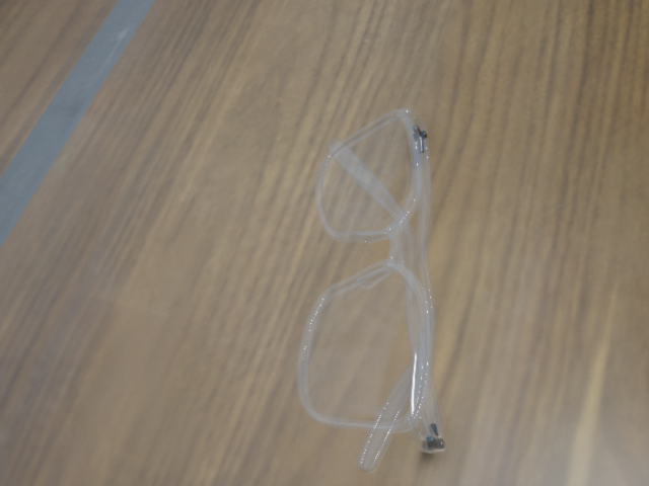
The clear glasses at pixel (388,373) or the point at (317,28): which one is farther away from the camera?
The point at (317,28), I'd say.
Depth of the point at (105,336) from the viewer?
It's roughly 12.2 inches from the lens.
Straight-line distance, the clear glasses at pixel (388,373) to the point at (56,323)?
Best guess: 5.3 inches.
